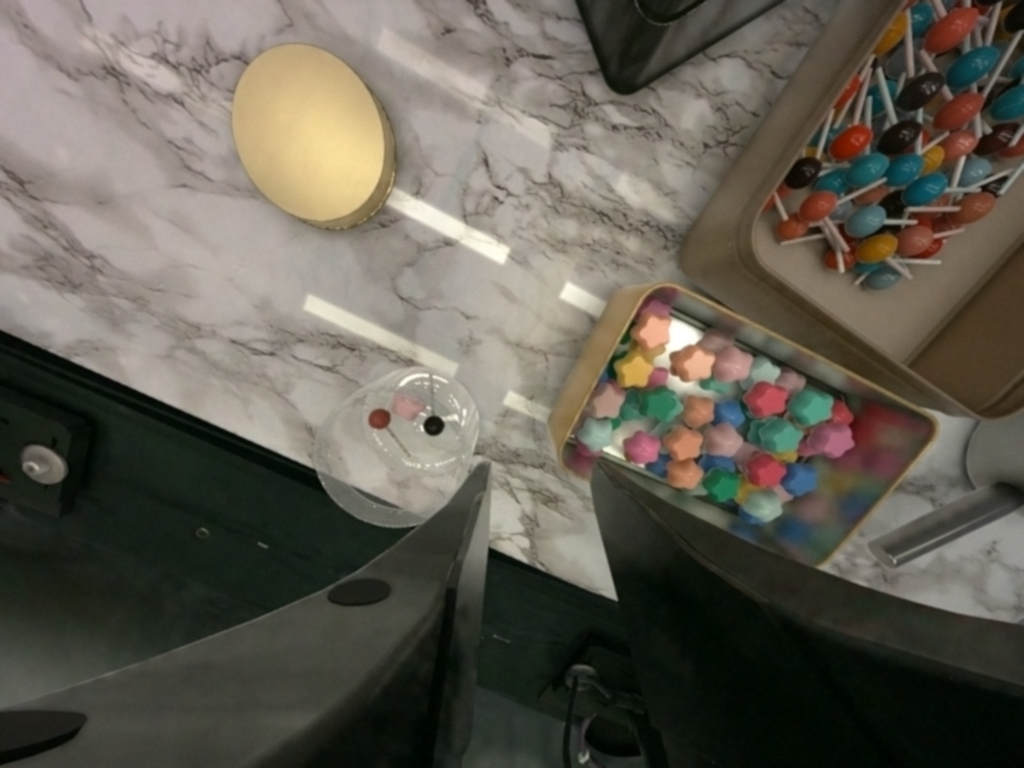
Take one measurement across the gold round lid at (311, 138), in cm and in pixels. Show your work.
Actual size ≈ 8.2 cm
Opposite edges: (260, 191), (366, 84)
Size in pixels = √((366 − 260)² + (191 − 84)²) = 151 px
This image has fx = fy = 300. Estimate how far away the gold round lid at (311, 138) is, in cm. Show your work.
Depth = focal length × actual size ÷ size in pixels = 300 × 8.2 ÷ 151 = 16.3 cm
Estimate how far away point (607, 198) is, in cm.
18.1
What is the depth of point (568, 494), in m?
0.23
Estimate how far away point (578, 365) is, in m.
0.20
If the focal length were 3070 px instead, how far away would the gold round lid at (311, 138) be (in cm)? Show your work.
Depth = focal length × actual size ÷ size in pixels = 3070 × 8.2 ÷ 151 = 166.7 cm
